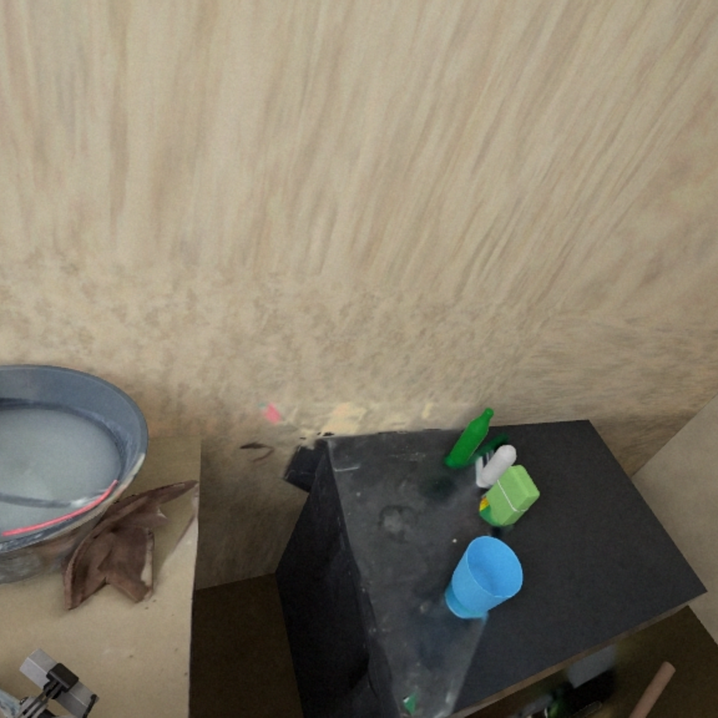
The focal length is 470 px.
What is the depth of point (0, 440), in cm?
66.9
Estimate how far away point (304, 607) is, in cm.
125.5
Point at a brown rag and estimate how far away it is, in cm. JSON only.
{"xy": [132, 566], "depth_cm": 69.8}
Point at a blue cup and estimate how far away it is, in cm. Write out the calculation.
Pixel: (473, 586)
Edges: (453, 591), (515, 554)
Size in the image = √((515 − 453)² + (591 − 554)²) = 72 px
Actual size ≈ 14.4 cm
Depth = focal length × actual size ÷ size in the image = 470 × 14.4 ÷ 72 = 94.0 cm
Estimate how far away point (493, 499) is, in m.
1.148
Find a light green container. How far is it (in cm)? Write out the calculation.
Pixel: (509, 499)
Edges: (496, 481), (526, 509)
Size in the image = √((526 − 496)² + (509 − 481)²) = 41 px
Actual size ≈ 9.5 cm
Depth = focal length × actual size ÷ size in the image = 470 × 9.5 ÷ 41 = 108.9 cm
